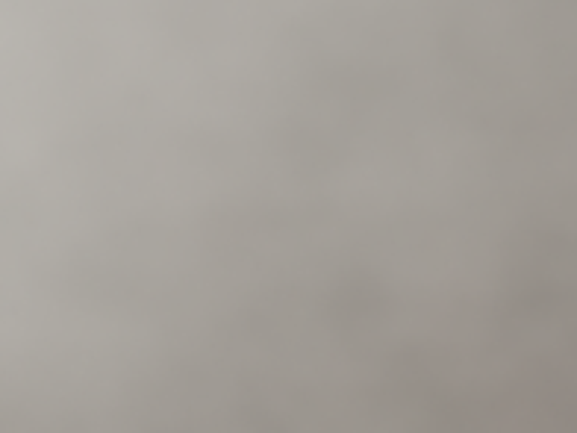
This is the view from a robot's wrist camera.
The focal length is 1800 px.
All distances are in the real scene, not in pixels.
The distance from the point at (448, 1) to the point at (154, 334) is 1.8cm.
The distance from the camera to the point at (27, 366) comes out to 7.4cm.
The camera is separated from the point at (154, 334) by 7.3cm.
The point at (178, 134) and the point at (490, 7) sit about 1.3cm from each other.
